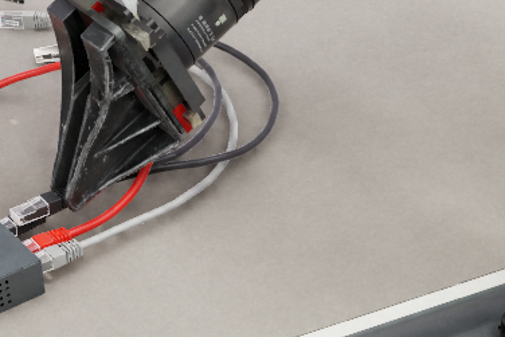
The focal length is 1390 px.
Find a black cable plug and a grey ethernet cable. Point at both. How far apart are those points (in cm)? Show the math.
Black cable plug: pixel (47, 207), depth ≈ 85.7 cm
Grey ethernet cable: pixel (176, 204), depth ≈ 88.5 cm
Difference in the image plane ≈ 8.1 cm
Depth difference = 88.5 − 85.7 = 2.8 cm
Total distance = √(difference in the image plane² + depth difference²) = √(8.1² + 2.8²) = 8.6 cm
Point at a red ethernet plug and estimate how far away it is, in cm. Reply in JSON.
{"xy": [58, 238], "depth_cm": 84.8}
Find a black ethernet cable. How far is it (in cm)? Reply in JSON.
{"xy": [194, 164], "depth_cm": 90.4}
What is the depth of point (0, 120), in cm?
100.3
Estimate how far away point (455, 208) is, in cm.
87.6
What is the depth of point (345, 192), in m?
0.90
